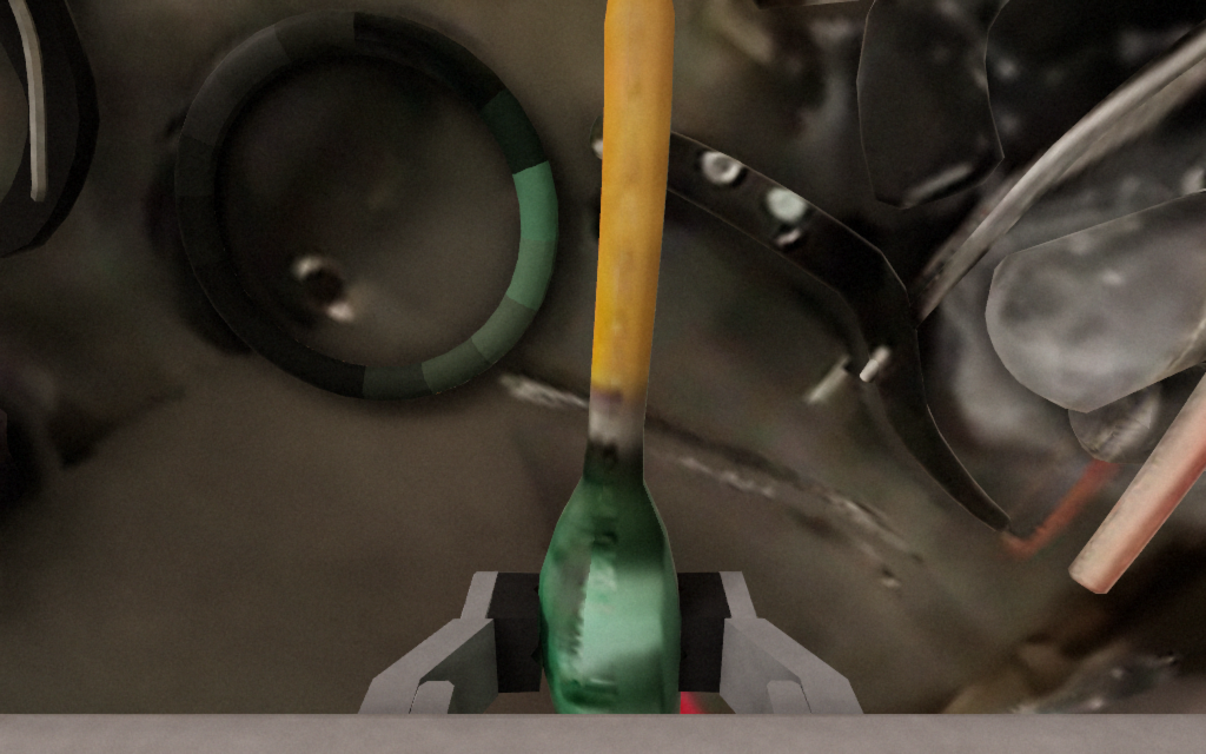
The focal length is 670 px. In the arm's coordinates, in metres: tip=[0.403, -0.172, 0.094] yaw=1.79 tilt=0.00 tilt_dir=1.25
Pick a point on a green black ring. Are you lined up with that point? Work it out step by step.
Green black ring: at (523, 301)
Spot straight below the gripper: (606, 465)
Error right in the picture ≈ -0.022 m
Error up in the picture ≈ 0.053 m
Picture right, in the arm's axes = (cos(yaw), sin(yaw)) = (cos(1.79), sin(1.79)) = (-0.217, 0.976)
Picture up, in the arm's axes = (-sin(yaw), cos(yaw)) = (-0.976, -0.217)
Move = error right * picture right + error up * picture up = -0.022 * (-0.217, 0.976) + 0.053 * (-0.976, -0.217) = (-0.047, -0.033) m
New position = tip + move = (0.403, -0.172) + (-0.047, -0.033) = (0.356, -0.205) m
Distance to move = sqrt((-0.047)^2 + (-0.033)^2) = 0.057 m
Lined up (within 0.02 m)? 0.057 >= 0.02, so no
